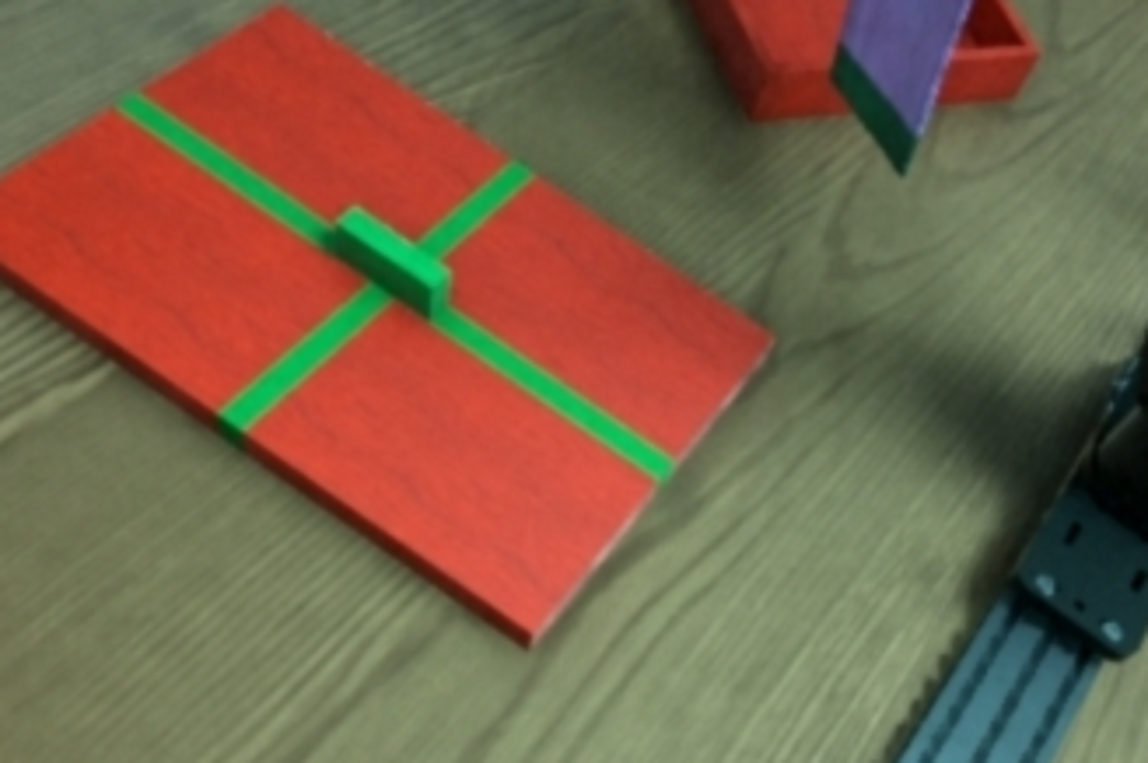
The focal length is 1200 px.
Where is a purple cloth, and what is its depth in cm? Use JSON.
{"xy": [901, 78], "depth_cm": 60.7}
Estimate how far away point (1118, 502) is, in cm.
60.6
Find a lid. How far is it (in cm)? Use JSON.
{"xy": [530, 383], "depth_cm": 57.5}
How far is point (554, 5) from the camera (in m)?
0.737
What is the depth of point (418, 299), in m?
0.567
